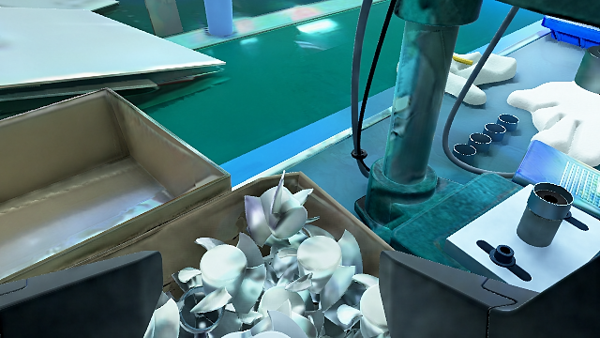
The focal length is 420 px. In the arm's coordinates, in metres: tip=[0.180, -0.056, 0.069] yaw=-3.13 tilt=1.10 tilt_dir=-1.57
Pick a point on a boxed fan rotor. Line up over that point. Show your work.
Boxed fan rotor: at (333, 257)
Spot straight below the gripper: below the picture
Gap right in the picture ≈ 0.026 m
Gap up in the picture ≈ 0.077 m
Picture right, in the arm's axes = (cos(yaw), sin(yaw)) = (cos(-3.13), sin(-3.13)) = (-1.000, -0.012)
Picture up, in the arm's axes = (-sin(yaw), cos(yaw)) = (0.012, -1.000)
Move = gap right × picture right + gap up × picture up = 0.026 × (-1.000, -0.012) + 0.077 × (0.012, -1.000) = (-0.025, -0.077) m
Goal = tip + move = (0.180, -0.056) + (-0.025, -0.077) = (0.155, -0.133) m
Distance to move = √((-0.025)² + (-0.077)²) = 0.081 m
Lined up before moving (within 0.02 m)? 0.081 ≥ 0.02, so no
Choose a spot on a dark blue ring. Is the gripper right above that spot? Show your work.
Dark blue ring: at (483, 139)
Spot straight below the gripper: below the picture
Gap right in the picture ≈ 0.207 m
Gap up in the picture ≈ 0.309 m
Picture right, in the arm's axes = (cos(yaw), sin(yaw)) = (cos(-3.13), sin(-3.13)) = (-1.000, -0.012)
Picture up, in the arm's axes = (-sin(yaw), cos(yaw)) = (0.012, -1.000)
Move = gap right × picture right + gap up × picture up = 0.207 × (-1.000, -0.012) + 0.309 × (0.012, -1.000) = (-0.203, -0.311) m
Goal = tip + move = (0.180, -0.056) + (-0.203, -0.311) = (-0.023, -0.367) m
Distance to move = √((-0.203)² + (-0.311)²) = 0.371 m
Lined up (within 0.02 m)? 0.371 ≥ 0.02, so no
